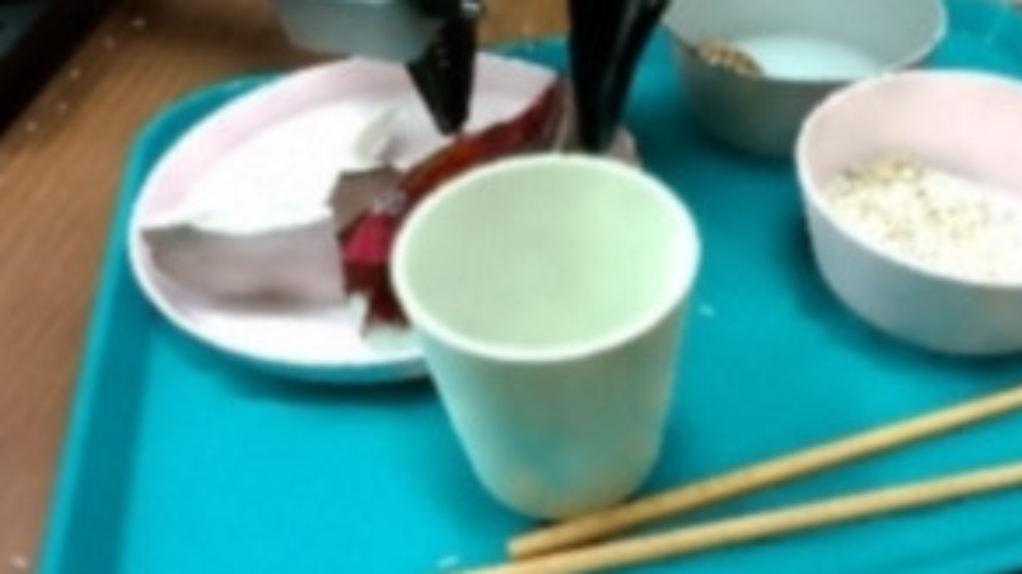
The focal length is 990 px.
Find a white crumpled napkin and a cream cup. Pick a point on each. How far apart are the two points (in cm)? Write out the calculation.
White crumpled napkin: at (288, 211), depth ~ 32.3 cm
Cream cup: at (596, 309), depth ~ 30.6 cm
Difference across the image ~ 10.6 cm
Depth difference = 32.3 - 30.6 = 1.7 cm
Distance = sqrt(difference across the image**2 + depth difference**2) = sqrt(10.6**2 + 1.7**2) = 10.7 cm
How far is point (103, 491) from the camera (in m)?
0.287
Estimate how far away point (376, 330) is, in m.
0.320
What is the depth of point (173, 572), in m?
0.276
